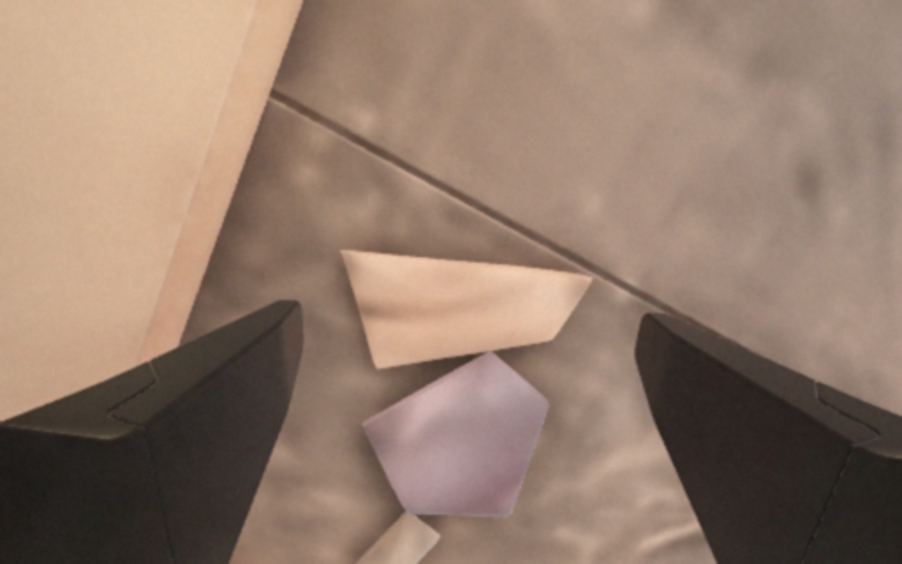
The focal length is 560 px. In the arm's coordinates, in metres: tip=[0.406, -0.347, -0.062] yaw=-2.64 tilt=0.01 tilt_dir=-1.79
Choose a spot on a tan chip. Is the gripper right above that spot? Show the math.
Tan chip: pixel (428, 296)
Where the gripper would land: (466, 293)
Offset right in the picture: about -0.009 m
Offset up in the picture: about -0.001 m
Picture right, in the arm's axes = (cos(yaw), sin(yaw)) = (cos(-2.64), sin(-2.64)) = (-0.877, -0.481)
Picture up, in the arm's axes = (-sin(yaw), cos(yaw)) = (0.481, -0.877)
Move = offset right * picture right + offset up * picture up = -0.009 * (-0.877, -0.481) + (-0.001) * (0.481, -0.877) = (0.007, 0.005) m
Target = tip + move = (0.406, -0.347) + (0.007, 0.005) = (0.413, -0.342) m
Distance to move = sqrt(0.007^2 + 0.005^2) = 0.009 m
Lined up (within 0.02 m)? 0.009 < 0.02, so yes
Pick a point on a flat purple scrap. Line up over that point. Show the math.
Flat purple scrap: pixel (428, 437)
Where the gripper would land: (466, 293)
Offset right in the picture: about -0.007 m
Offset up in the picture: about -0.040 m
Picture right, in the arm's axes = (cos(yaw), sin(yaw)) = (cos(-2.64), sin(-2.64)) = (-0.877, -0.481)
Picture up, in the arm's axes = (-sin(yaw), cos(yaw)) = (0.481, -0.877)
Move = offset right * picture right + offset up * picture up = -0.007 * (-0.877, -0.481) + (-0.040) * (0.481, -0.877) = (-0.013, 0.038) m
Target = tip + move = (0.406, -0.347) + (-0.013, 0.038) = (0.393, -0.309) m
Distance to move = sqrt((-0.013)^2 + 0.038^2) = 0.040 m
Lined up before the move (within 0.02 m)? 0.040 >= 0.02, so no
